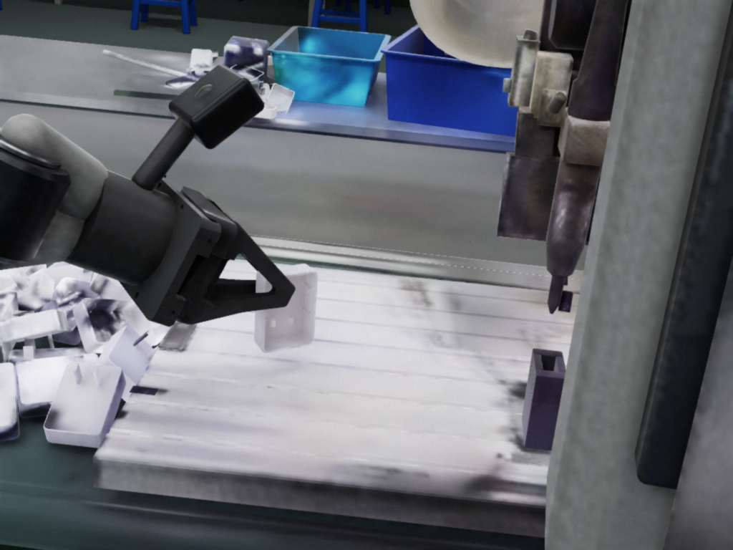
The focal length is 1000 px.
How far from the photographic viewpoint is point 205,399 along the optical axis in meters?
0.623

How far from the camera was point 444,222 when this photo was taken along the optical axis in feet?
3.559

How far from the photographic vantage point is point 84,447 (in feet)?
2.040

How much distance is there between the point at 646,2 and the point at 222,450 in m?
0.353

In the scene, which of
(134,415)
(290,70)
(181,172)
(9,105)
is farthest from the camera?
(290,70)

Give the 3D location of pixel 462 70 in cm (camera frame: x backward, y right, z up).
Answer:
(-142.0, 13.6, 29.1)

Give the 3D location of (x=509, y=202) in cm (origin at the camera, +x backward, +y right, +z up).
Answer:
(-59.2, 8.5, 4.3)

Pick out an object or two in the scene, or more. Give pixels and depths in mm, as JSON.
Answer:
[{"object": "white plug housing", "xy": [94, 407], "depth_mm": 624}, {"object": "loose plug housing", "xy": [39, 327], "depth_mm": 680}]

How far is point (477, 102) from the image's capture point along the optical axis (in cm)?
143.7

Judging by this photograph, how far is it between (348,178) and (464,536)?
0.693 m

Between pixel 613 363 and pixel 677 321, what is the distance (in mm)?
38

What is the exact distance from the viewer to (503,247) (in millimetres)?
1027

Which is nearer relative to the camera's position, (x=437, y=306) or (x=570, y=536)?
(x=570, y=536)

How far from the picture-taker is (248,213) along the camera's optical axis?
1.062 m

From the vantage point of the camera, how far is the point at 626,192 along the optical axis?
35.0cm

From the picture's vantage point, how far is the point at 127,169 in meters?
1.169

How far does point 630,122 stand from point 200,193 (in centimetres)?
32.9

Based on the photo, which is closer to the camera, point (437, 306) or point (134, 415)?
point (134, 415)
